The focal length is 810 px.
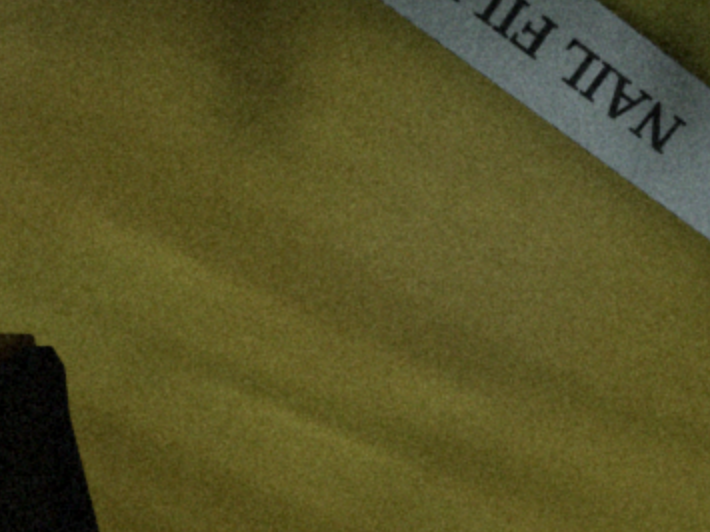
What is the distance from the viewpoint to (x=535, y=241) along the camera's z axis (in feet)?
0.462

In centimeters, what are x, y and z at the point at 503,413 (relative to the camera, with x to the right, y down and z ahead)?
(2.9, 2.8, 15.4)

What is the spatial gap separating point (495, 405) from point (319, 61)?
7.1cm

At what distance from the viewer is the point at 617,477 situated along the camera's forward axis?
15.5 centimetres

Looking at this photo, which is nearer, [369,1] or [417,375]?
[369,1]

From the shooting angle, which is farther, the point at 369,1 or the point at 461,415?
the point at 461,415

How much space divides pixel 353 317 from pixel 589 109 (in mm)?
57

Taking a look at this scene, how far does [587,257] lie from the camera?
14.0 centimetres

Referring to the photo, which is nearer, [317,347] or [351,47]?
[351,47]

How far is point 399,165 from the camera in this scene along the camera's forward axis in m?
0.140

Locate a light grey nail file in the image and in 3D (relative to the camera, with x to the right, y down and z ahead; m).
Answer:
(629, 85), at (0.044, -0.029, 0.125)

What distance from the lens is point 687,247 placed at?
13.7 centimetres

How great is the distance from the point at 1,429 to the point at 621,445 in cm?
12.3

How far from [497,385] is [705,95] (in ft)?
0.210

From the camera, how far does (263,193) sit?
0.146m

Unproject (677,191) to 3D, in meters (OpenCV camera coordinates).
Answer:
(0.053, -0.012, 0.130)

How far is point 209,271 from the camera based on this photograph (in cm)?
15.3

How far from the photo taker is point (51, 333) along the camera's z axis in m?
0.163
